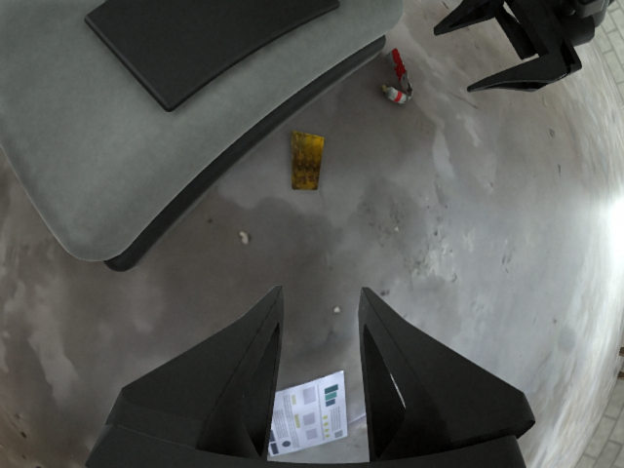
Along where the gripper points, the separation between its tips and the printed card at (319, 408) is 13.4 centimeters.
Right now, the thin rectangular panel is 33.0 centimeters from the gripper tips.
Projected onto the approach axis, the distance from the fingertips to the surface at (275, 36) comes to 16.4 centimeters.
For the fingers to point right at the printed card, the wrist-cam view says move down.
Measured sideways from the fingers, the position of the surface at (222, 284) is 12.9 centimeters to the left.
The distance from the fingertips to the surface at (251, 200) is 29.3 centimeters.
The left/right gap between the gripper fingers and the surface at (275, 36) measures 3.9 centimeters to the left.
